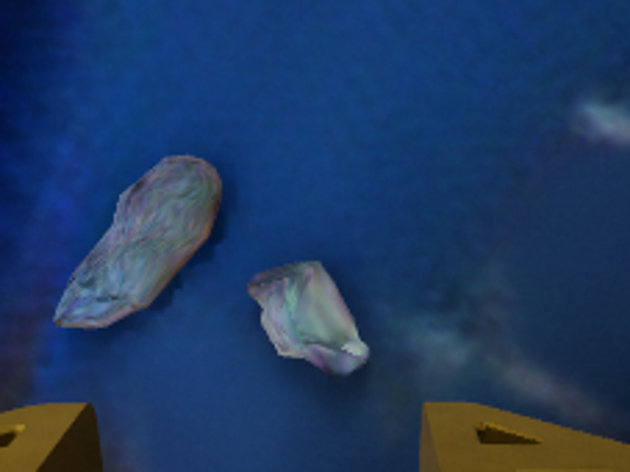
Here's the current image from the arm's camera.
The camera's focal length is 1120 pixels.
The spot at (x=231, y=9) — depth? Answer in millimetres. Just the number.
176
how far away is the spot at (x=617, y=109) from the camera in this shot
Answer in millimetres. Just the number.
170
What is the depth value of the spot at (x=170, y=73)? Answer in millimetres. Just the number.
173
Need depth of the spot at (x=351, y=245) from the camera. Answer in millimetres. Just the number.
165
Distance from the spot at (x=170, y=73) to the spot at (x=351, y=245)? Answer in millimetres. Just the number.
39
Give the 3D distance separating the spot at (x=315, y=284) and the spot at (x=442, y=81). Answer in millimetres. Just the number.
39
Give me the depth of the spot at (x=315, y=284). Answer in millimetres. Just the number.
158
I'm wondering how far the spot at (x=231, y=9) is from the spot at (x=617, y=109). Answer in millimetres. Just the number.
62
